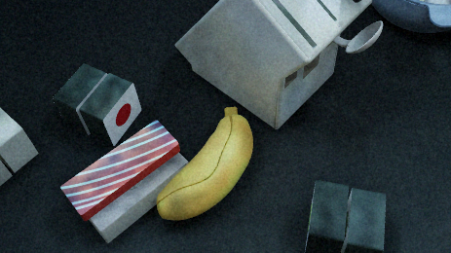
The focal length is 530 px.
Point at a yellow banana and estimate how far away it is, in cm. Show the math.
Pixel: (194, 191)
Opposite edges: (173, 219), (248, 123)
Apparent size = √((248 - 173)² + (219 - 123)²) = 122 px
Physical size ≈ 8.3 cm
Depth = focal length × physical size / apparent size = 530 × 8.3 / 122 = 36.1 cm
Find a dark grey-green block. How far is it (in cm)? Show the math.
Pixel: (329, 199)
Opposite edges: (309, 216), (345, 220)
Apparent size = √((345 - 309)² + (220 - 216)²) = 36 px
Physical size ≈ 2.2 cm
Depth = focal length × physical size / apparent size = 530 × 2.2 / 36 = 32.4 cm
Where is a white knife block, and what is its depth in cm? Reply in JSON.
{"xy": [279, 33], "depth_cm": 31.8}
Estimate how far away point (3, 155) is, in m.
0.368
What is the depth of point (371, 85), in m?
0.432
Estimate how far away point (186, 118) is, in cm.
41.6
